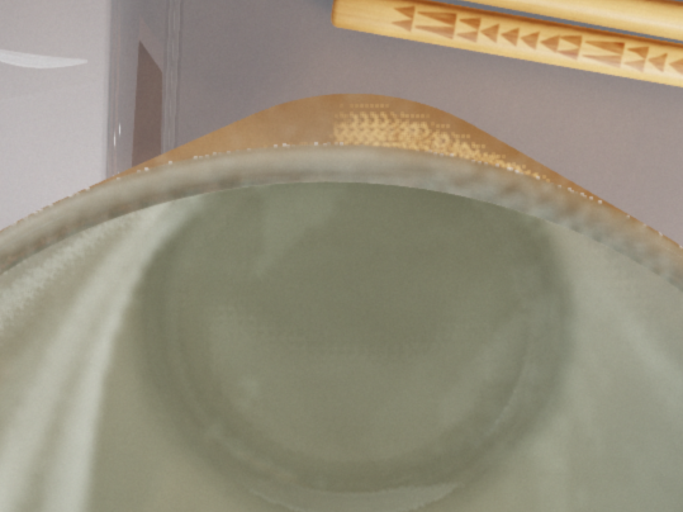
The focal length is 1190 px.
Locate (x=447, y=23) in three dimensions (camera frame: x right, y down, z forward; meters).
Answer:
(0.018, -0.039, 0.203)

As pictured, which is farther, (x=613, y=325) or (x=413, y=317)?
(x=413, y=317)

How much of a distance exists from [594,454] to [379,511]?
0.035 metres

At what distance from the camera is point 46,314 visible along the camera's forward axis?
112 millimetres

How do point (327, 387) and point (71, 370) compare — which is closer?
point (71, 370)

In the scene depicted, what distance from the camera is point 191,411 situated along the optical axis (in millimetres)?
157

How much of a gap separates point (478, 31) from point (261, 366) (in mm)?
77

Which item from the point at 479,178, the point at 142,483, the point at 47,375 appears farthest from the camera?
the point at 142,483

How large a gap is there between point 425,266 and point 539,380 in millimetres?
21

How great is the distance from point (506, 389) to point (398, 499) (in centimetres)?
2.1

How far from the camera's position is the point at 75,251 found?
103mm

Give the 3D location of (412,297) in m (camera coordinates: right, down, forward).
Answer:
(0.009, 0.005, 0.154)

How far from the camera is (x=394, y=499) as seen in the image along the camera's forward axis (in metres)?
0.159

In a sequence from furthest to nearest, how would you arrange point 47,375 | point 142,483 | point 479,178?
1. point 142,483
2. point 47,375
3. point 479,178

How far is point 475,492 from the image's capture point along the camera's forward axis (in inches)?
6.09

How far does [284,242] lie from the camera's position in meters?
0.152

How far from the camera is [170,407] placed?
15.5 centimetres

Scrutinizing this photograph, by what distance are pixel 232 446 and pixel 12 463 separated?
0.049m

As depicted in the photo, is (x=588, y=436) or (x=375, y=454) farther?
(x=375, y=454)

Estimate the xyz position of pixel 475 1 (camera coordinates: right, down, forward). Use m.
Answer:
(0.023, -0.043, 0.204)

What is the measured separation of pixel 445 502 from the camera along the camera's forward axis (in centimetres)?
15.6

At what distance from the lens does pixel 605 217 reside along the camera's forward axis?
6.7cm
